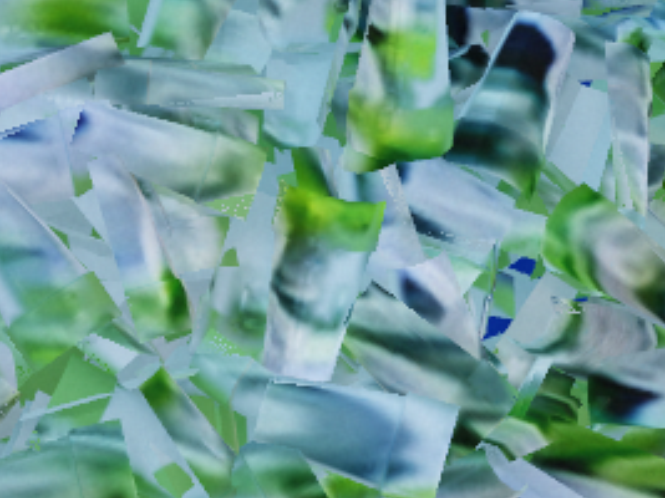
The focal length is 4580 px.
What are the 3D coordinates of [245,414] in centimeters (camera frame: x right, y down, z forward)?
(-2.7, 5.1, 140.4)

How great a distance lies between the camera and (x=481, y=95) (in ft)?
4.78

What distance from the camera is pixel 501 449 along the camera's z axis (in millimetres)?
1421

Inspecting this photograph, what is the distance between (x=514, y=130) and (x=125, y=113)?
0.417ft

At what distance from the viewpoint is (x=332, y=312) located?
1402 millimetres

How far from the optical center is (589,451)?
1.45 m

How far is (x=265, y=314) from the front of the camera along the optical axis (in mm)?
1417

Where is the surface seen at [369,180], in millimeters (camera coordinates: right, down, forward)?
(12, -21, 1411)

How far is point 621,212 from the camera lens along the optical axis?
146.8cm

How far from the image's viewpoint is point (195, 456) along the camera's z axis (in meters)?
1.39

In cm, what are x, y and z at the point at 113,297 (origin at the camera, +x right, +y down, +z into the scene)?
(-6.8, 1.5, 142.0)

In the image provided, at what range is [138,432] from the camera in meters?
1.40

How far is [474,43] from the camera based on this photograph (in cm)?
147.8
